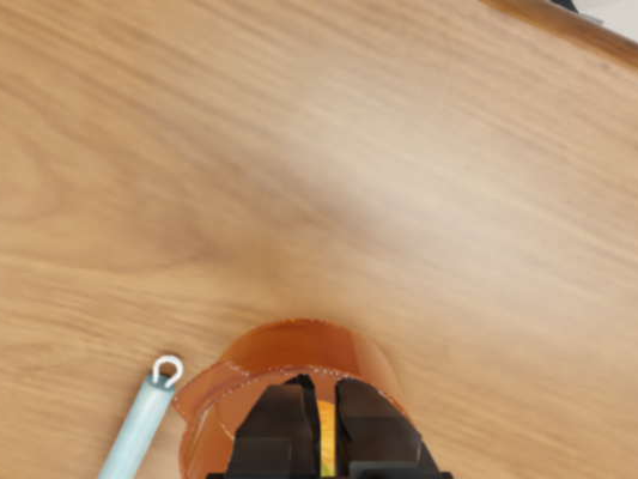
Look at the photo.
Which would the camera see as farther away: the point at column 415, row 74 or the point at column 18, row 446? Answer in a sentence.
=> The farther one is the point at column 18, row 446.
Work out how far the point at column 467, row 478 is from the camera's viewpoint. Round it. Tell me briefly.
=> 21 cm or so.
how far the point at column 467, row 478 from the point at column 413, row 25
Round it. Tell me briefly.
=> About 20 cm.
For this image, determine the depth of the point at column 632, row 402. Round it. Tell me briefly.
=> Around 19 cm.
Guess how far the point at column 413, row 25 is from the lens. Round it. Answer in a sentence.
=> I'd estimate 14 cm.
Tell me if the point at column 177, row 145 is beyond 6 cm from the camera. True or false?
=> True
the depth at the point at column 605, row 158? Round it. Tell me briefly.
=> Close to 16 cm.
